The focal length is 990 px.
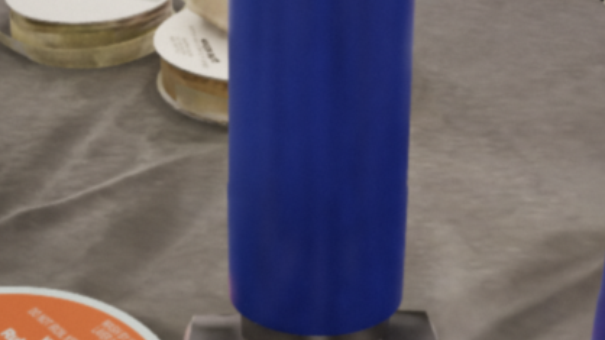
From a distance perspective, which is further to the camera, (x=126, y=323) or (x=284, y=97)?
(x=126, y=323)

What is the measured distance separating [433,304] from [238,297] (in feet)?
0.726

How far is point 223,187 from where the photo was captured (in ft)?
1.190

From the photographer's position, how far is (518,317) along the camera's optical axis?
0.296m

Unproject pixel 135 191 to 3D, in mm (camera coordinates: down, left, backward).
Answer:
(8, 61, -357)

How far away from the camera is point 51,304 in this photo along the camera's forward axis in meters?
0.261

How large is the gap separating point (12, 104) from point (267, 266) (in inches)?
14.12

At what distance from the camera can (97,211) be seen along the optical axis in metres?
0.345

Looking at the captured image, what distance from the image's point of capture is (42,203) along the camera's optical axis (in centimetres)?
35.3

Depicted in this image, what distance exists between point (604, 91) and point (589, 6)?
0.341 feet

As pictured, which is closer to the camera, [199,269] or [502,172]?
[199,269]

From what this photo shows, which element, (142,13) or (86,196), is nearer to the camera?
(86,196)

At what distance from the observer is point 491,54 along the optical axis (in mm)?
469

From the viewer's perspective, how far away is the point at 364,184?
0.265 ft

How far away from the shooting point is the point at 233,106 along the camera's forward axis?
82 millimetres

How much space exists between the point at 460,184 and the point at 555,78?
106 millimetres

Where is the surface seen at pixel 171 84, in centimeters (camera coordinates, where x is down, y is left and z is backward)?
(-3.6, 5.5, -41.7)

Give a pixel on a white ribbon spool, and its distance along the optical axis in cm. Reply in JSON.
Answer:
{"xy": [51, 19], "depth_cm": 44.8}
